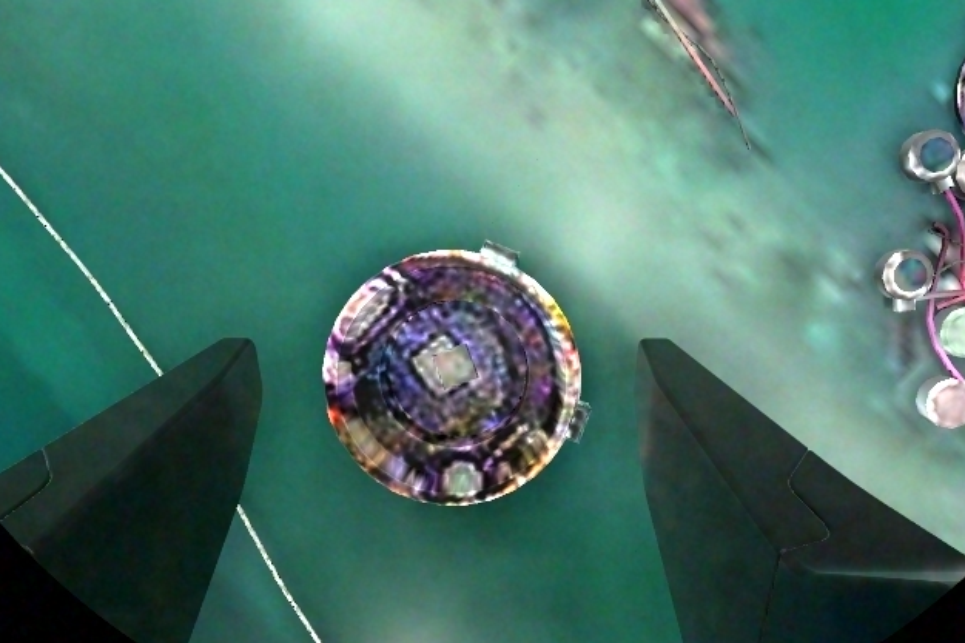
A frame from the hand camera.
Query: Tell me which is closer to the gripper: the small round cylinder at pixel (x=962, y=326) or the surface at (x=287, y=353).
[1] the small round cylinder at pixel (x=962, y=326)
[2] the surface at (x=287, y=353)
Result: 2
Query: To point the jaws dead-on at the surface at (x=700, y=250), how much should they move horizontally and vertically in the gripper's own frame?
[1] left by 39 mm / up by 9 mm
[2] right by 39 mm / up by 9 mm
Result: 2
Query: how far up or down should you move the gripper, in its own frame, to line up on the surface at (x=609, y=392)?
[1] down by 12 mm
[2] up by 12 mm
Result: 1
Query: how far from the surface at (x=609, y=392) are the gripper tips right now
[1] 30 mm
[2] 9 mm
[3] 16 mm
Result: 1
